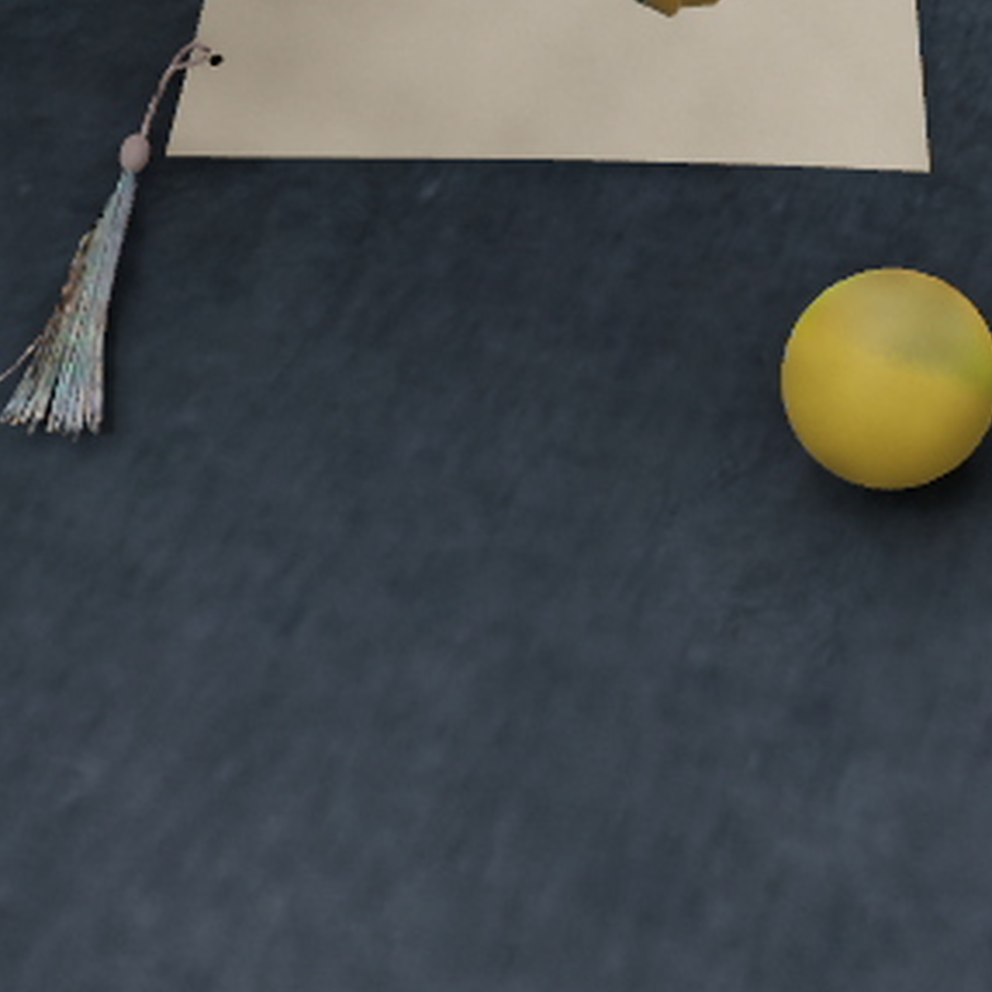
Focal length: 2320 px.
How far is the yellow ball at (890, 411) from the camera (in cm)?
51.7
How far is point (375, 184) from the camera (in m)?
0.60
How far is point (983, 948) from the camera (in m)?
0.49
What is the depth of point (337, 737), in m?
0.53
